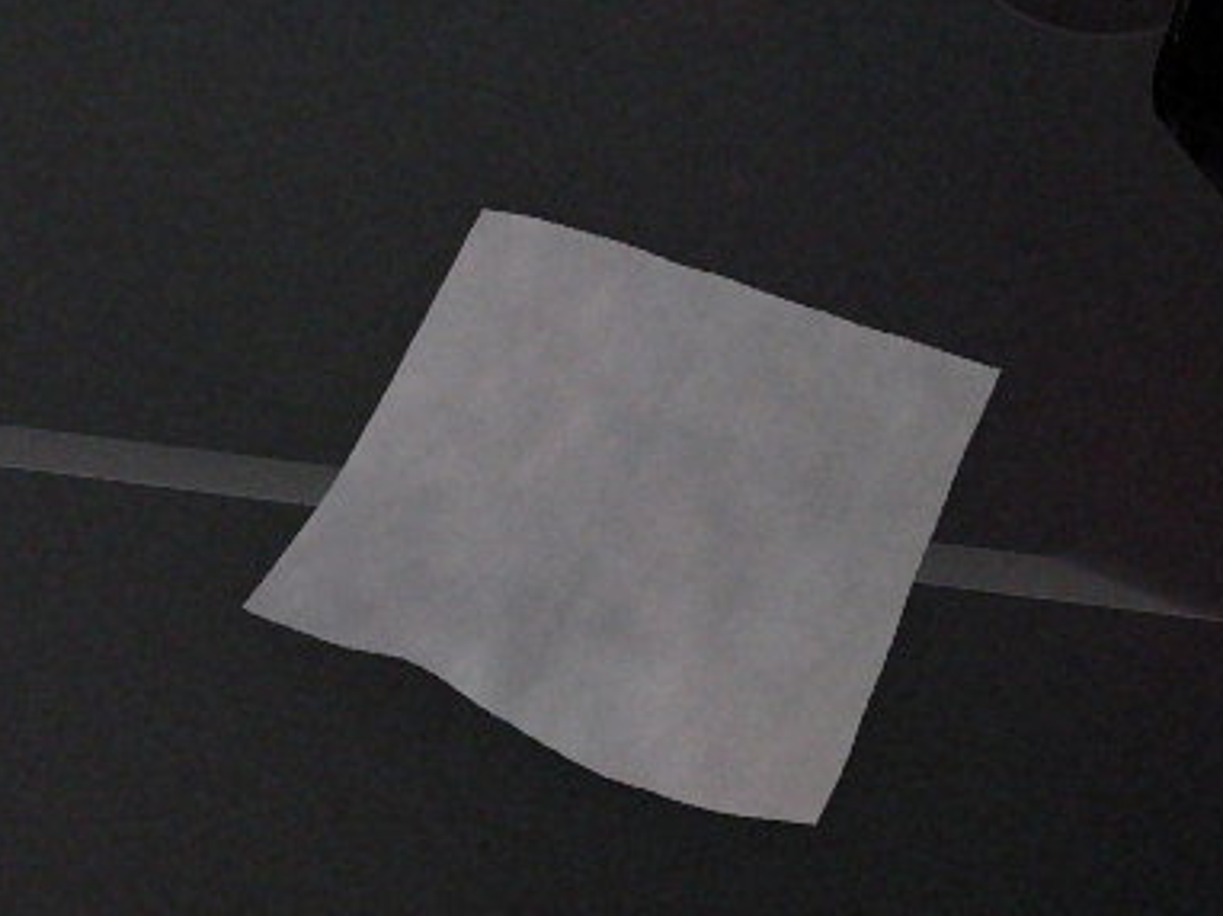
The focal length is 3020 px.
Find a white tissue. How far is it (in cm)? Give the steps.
Pixel: (584, 539)
Edges: (378, 405), (902, 612)
Size in the image = sqrt((902 - 378)^2 + (612 - 405)^2) = 563 px
Real size ≈ 10.4 cm
Depth = focal length * real size / size in the image = 3020 * 10.4 / 563 = 55.8 cm
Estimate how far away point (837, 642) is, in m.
0.525
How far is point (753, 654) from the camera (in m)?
0.523
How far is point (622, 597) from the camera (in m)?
0.531
